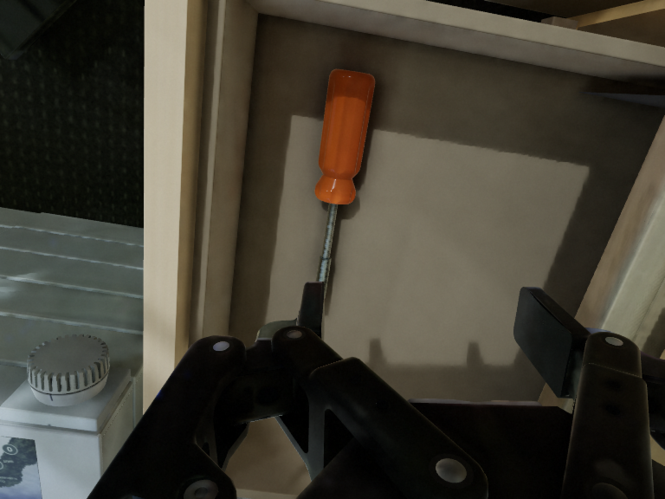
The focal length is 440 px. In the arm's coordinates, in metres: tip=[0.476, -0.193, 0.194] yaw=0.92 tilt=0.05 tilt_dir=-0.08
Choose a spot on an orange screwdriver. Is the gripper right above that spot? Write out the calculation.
Orange screwdriver: pixel (345, 84)
Where the gripper would land: (374, 193)
Error right in the image ≈ -0.025 m
Error up in the image ≈ 0.078 m
Image right, in the arm's axes = (cos(yaw), sin(yaw)) = (cos(0.92), sin(0.92)) = (0.606, 0.796)
Image up, in the arm's axes = (-sin(yaw), cos(yaw)) = (-0.796, 0.606)
Move = error right × image right + error up × image up = -0.025 × (0.606, 0.796) + 0.078 × (-0.796, 0.606) = (-0.077, 0.027) m
Target = tip + move = (0.476, -0.193) + (-0.077, 0.027) = (0.399, -0.166) m
Length of the move = √((-0.077)² + 0.027²) = 0.082 m
Lined up (within 0.02 m)? 0.082 ≥ 0.02, so no
